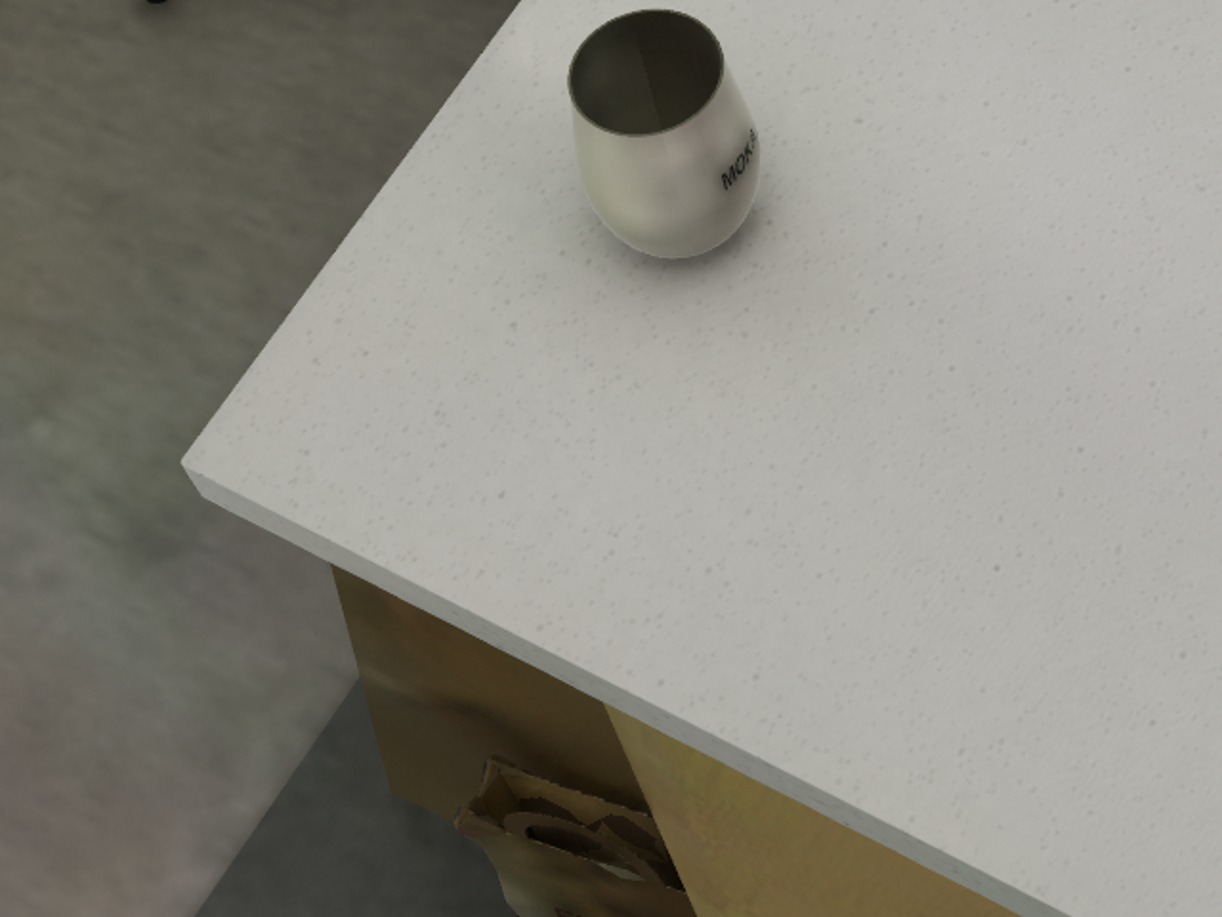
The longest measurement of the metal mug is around 0.12 m.
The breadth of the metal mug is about 0.08 m.
